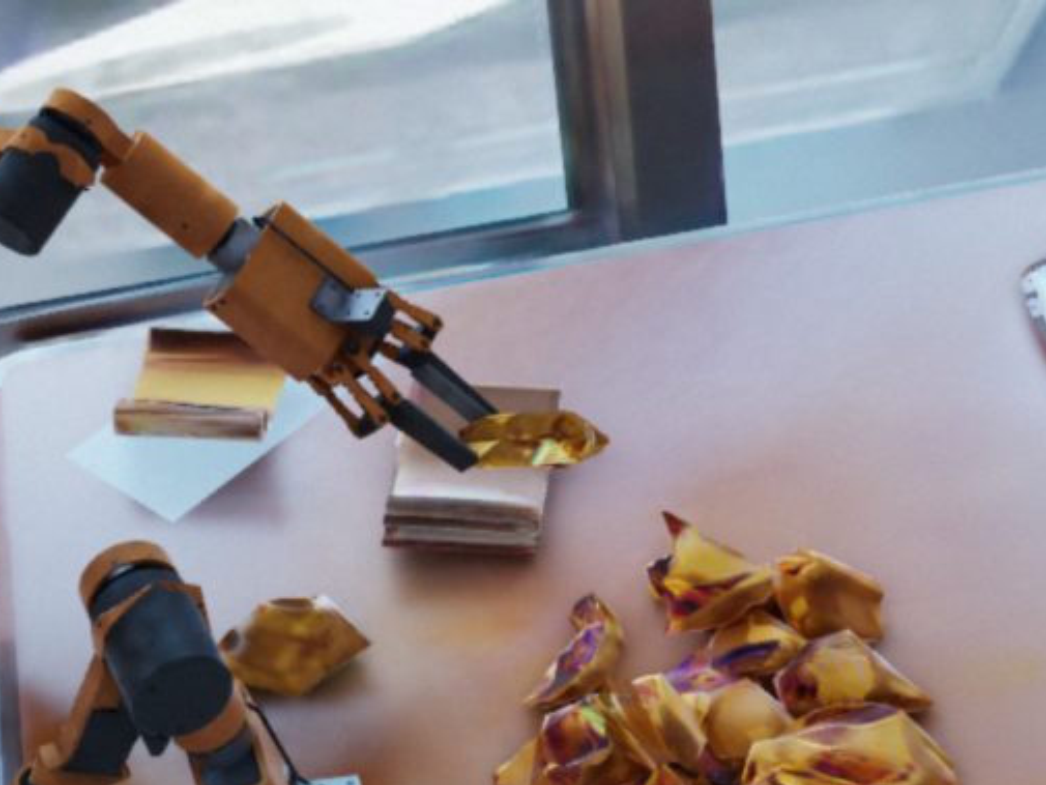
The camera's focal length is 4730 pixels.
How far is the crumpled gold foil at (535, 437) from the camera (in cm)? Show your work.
Physical size ≈ 3.6 cm
Opposite edges: (535, 412), (535, 466)
Size in pixels = 466 − 412 = 54 px
Distance = focal length × physical size / size in pixels = 4730 × 3.6 / 54 = 315.3 cm
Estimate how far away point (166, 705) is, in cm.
237.8
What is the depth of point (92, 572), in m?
2.425
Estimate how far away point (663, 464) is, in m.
3.228
